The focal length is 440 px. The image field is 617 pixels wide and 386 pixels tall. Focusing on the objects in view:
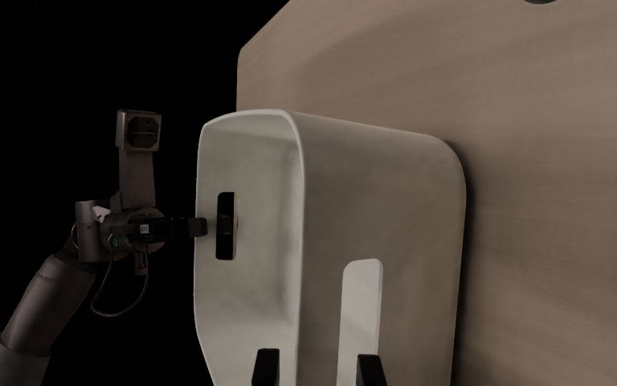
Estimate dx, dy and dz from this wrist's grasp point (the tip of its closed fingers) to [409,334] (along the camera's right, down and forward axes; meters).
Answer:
(0.044, -0.002, 0.035)

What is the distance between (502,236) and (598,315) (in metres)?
0.05

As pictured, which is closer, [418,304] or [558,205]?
[558,205]

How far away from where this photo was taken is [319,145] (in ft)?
0.61

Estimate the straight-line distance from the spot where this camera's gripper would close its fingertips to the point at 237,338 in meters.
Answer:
0.25

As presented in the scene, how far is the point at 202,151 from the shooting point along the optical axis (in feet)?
1.39

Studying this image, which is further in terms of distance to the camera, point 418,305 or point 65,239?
point 65,239

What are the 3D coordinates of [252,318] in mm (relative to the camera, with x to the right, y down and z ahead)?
(-56, 125, 441)

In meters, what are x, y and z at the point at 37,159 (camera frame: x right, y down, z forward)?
(-0.851, -0.105, 1.387)

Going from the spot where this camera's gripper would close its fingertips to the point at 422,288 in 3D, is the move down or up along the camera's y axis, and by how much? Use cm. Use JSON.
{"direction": "up", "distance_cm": 2.3}

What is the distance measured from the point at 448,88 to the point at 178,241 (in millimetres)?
1529

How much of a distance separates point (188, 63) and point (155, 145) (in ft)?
3.38

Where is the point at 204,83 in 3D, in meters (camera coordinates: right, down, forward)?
(-0.355, -0.374, 1.507)

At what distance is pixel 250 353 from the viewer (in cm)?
38.0

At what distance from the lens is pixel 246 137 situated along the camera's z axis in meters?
0.42

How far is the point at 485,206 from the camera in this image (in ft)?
0.70

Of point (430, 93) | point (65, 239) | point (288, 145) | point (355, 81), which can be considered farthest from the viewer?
point (65, 239)

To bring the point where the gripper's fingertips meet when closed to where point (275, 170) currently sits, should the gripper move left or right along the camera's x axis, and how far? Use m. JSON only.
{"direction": "left", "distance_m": 0.037}

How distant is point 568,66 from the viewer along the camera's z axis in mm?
176

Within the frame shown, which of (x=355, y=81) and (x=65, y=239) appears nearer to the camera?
(x=355, y=81)

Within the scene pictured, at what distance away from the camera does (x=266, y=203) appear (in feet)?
1.48

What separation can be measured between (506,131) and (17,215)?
5.189 ft

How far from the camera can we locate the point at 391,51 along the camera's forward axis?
0.956 ft

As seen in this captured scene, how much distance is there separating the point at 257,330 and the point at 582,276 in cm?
31.1

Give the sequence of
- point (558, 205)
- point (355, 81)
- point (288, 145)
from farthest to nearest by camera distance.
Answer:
point (288, 145), point (355, 81), point (558, 205)

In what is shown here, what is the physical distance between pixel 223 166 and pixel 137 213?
0.514 feet

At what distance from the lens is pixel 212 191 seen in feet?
1.42
